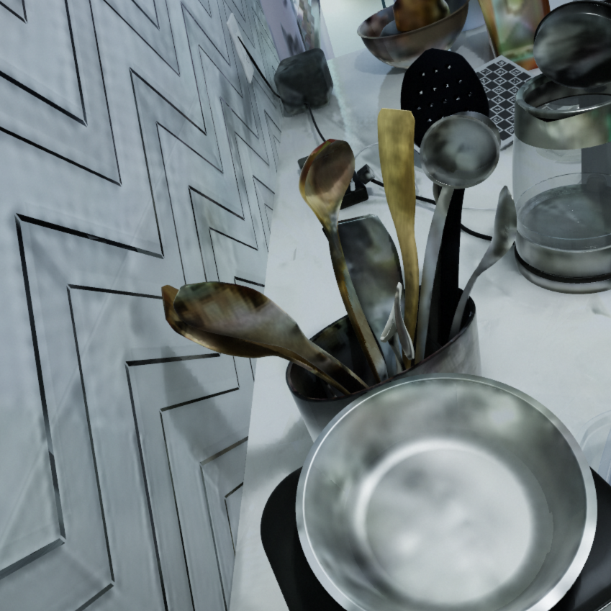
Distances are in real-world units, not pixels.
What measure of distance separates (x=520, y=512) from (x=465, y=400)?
0.200 feet

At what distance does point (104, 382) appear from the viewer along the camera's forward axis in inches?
16.95

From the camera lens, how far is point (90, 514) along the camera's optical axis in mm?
382

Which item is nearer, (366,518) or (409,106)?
(366,518)

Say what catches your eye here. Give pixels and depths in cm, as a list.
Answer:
- steel bowl (475, 540): 27.8 cm
- grey utensil (390, 333): 54.8 cm
- small speaker (311, 64): 132.7 cm
- glass kettle (577, 206): 63.4 cm
- wooden spoon (272, 322): 47.5 cm

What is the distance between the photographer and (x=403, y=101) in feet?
1.93

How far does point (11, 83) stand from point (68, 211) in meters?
0.10

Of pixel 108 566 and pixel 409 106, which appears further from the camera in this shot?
pixel 409 106

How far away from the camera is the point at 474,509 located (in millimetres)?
289

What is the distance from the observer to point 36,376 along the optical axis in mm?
359

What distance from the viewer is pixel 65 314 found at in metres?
0.40

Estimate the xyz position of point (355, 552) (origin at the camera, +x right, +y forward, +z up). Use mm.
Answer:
(25, 288, -123)

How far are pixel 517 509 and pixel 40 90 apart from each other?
43.3cm

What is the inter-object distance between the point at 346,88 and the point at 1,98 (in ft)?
3.92

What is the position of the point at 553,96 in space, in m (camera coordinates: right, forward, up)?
(0.299, 0.684, 0.253)

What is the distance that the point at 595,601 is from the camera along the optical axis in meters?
0.25

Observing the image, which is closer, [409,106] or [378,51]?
[409,106]

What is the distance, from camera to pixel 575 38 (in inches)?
23.17
